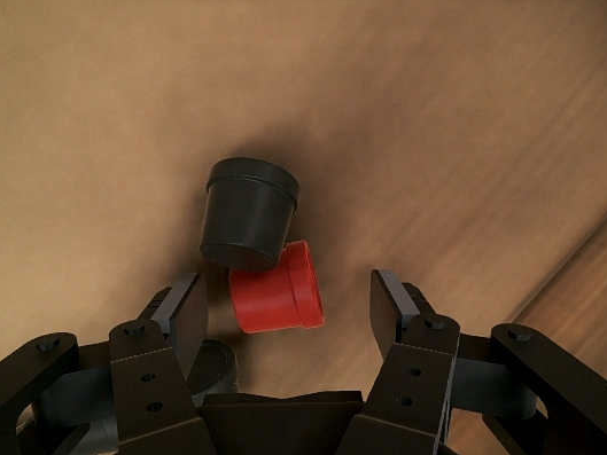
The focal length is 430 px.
From the lens, the point at (363, 42) is about 14.7 centimeters away.
From where the picture was taken, the point at (539, 387) is about 8.7 centimeters away.
In this photo, of the point at (588, 172) and the point at (31, 426), the more distant one is the point at (588, 172).
Seen from the camera, the point at (76, 88) lies at a depth of 13.7 centimeters.
As the crow flies, the point at (363, 42) to the point at (588, 172) is 10.6 centimeters.
The point at (539, 387) and the point at (31, 426) are 11.4 centimeters apart.
In this image, the depth of the point at (599, 217) is roughly 18.1 centimeters.
